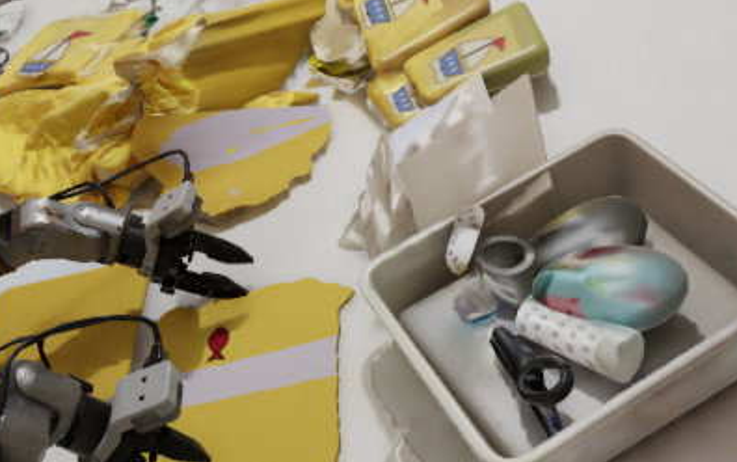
Roughly how much farther back than the spot at x=698, y=444 is the yellow cloth @ x=265, y=144? Measure in mm. Format: JSON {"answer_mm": 423}
Roughly how much farther back than the spot at x=376, y=399 is the spot at x=482, y=120? Measure in mm. Format: JSON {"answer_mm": 179}
Roughly how much farther back than the spot at x=609, y=133 is the spot at x=296, y=196? Measure in mm. Format: JSON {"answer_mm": 191}
